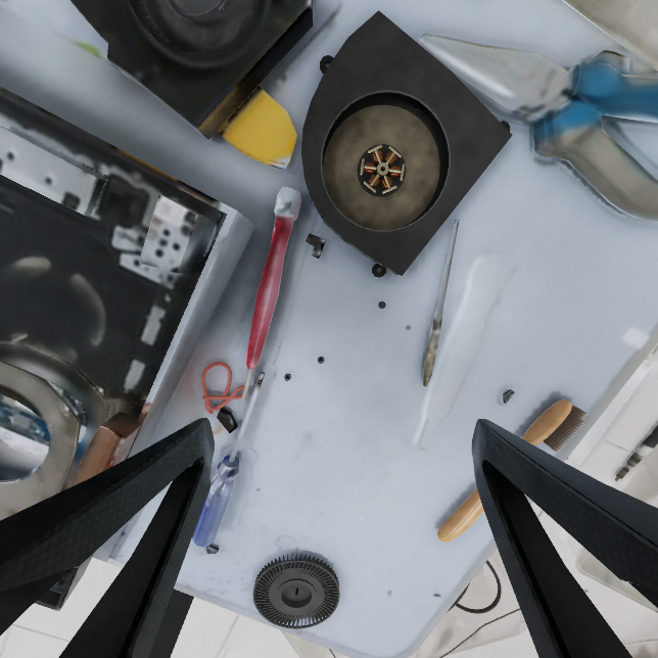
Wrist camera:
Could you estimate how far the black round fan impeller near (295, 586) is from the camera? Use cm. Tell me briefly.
It's about 20.1 cm away.
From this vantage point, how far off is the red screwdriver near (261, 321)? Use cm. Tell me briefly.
The depth is 14.4 cm.
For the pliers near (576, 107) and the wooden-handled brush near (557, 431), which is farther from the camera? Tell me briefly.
It's the wooden-handled brush.
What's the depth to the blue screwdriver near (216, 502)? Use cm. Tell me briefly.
About 16.8 cm.
